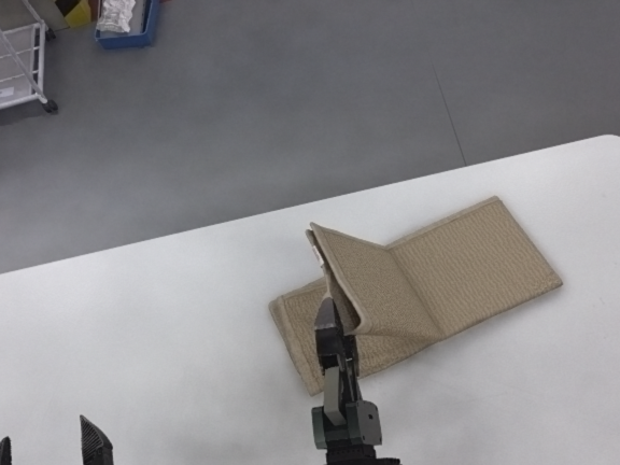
I want to know how far the rack @ (5, 94) is from the crumpled white wrapping @ (116, 16).
A. 102 cm
B. 51 cm
B
Give the range difference of the crumpled white wrapping @ (116, 16) relative to pixel (567, 301).
A. 146 cm
B. 293 cm
C. 588 cm
A
What's the camera depth reading for the rack @ (5, 94)?
A. 230 cm
B. 134 cm
A
What is the depth separation between pixel (509, 93) and the blue bin @ (114, 42), the farther of the two?
A. 22 cm
B. 33 cm
B
So which is further, pixel (233, 78) or the long beige towel @ (449, 272)?
A. the long beige towel @ (449, 272)
B. pixel (233, 78)
B
Which has the lower depth value, pixel (392, 413) or pixel (99, 203)?
A. pixel (392, 413)
B. pixel (99, 203)
A
How far does the blue bin @ (114, 42) sit from pixel (99, 203)?
A. 32 cm
B. 21 cm
C. 70 cm
D. 47 cm
C
Range to pixel (418, 171)?
A. 198 cm
B. 97 cm
C. 139 cm
A
